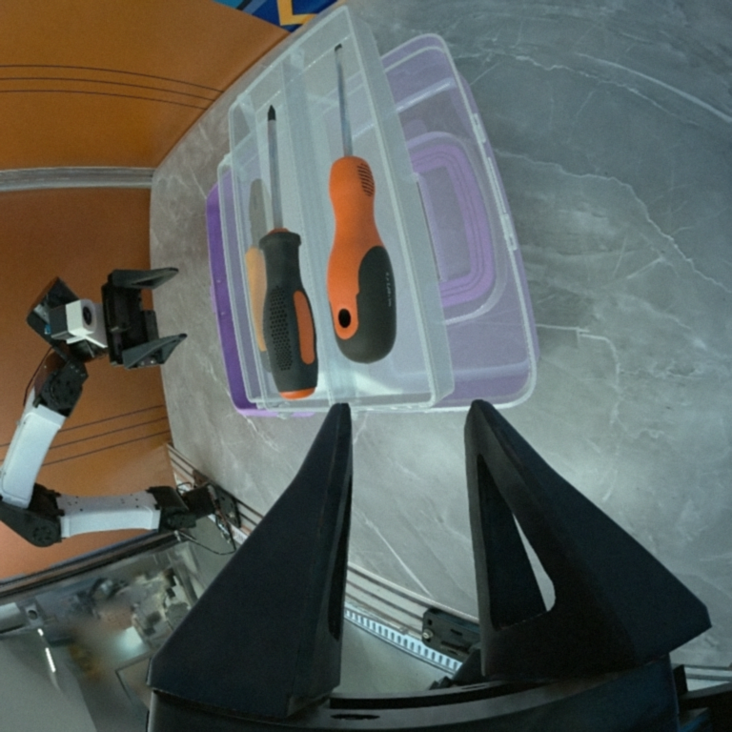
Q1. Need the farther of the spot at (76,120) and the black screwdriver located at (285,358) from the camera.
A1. the spot at (76,120)

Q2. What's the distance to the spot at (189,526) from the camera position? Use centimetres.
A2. roughly 59.8cm

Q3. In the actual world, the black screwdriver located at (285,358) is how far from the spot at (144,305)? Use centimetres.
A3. roughly 83.7cm

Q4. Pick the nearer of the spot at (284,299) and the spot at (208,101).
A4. the spot at (284,299)

